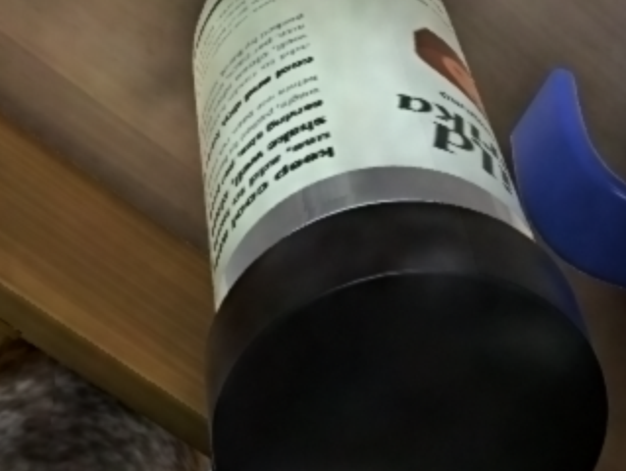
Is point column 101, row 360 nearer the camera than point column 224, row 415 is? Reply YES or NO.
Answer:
NO
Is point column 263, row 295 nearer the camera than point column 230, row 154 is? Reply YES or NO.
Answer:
YES
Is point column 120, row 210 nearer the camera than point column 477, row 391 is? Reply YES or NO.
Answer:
NO
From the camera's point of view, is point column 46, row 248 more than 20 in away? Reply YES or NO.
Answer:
NO
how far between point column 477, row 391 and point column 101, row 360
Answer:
roughly 3.3 in
